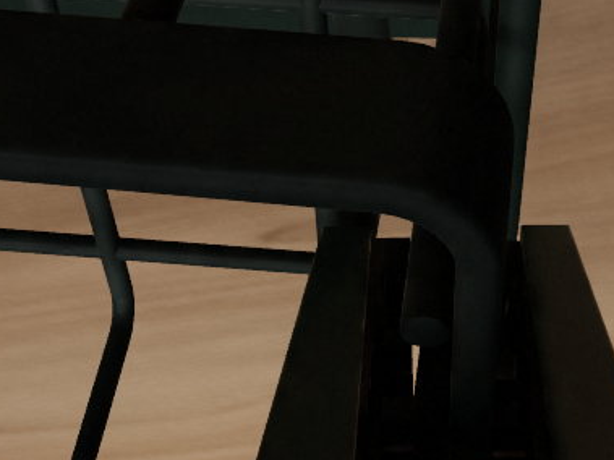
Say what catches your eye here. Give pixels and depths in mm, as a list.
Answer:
- dark grey wire basket (91, 110): 59 mm

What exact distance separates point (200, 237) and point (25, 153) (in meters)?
0.198

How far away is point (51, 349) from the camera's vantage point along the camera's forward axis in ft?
0.944

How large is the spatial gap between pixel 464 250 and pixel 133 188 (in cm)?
1.5

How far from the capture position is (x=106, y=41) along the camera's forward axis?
2.46 inches

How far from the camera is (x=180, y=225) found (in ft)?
0.833

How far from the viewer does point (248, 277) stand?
26.4 cm

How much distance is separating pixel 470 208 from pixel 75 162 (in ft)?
0.058

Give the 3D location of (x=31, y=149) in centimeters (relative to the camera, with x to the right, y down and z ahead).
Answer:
(-1.2, -0.4, 5.8)

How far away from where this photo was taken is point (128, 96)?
0.196ft

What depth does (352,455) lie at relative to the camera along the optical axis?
77 mm

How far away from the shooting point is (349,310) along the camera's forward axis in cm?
9.2

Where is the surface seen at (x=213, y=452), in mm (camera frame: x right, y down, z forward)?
(-23, 55, 314)

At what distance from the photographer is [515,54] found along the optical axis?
0.450 ft
